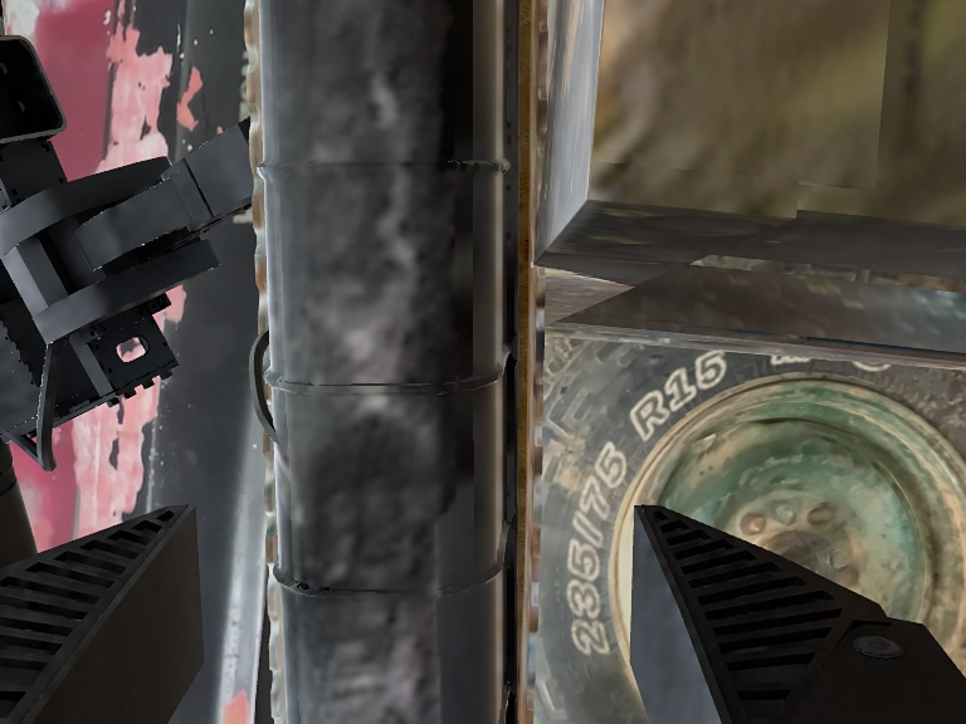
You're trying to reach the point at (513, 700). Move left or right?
right
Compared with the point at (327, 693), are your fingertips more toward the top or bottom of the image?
top
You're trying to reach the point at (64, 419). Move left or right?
left
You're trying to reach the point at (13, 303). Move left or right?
left
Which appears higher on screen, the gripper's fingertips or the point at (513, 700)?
the gripper's fingertips
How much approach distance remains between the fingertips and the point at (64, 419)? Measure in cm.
roughly 32.7 cm
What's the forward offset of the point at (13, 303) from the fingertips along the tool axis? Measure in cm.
roughly 34.3 cm
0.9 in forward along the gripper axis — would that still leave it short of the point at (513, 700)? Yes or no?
no
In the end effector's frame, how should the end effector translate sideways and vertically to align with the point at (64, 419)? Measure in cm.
left by 18.8 cm, down by 5.9 cm
